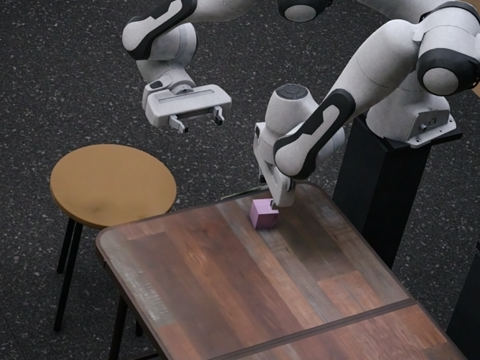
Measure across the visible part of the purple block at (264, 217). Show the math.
Real size ≈ 6.9 cm
Edges: (263, 199), (265, 229)
Size in the image = √((265 - 263)² + (229 - 199)²) = 30 px
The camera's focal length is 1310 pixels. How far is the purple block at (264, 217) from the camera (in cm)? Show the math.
Depth = focal length × real size / size in the image = 1310 × 6.9 / 30 = 301.3 cm
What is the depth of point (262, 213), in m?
2.98
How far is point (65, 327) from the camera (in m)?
3.61
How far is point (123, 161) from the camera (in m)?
3.50
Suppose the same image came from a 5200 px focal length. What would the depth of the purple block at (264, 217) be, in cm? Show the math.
Depth = focal length × real size / size in the image = 5200 × 6.9 / 30 = 1196.0 cm
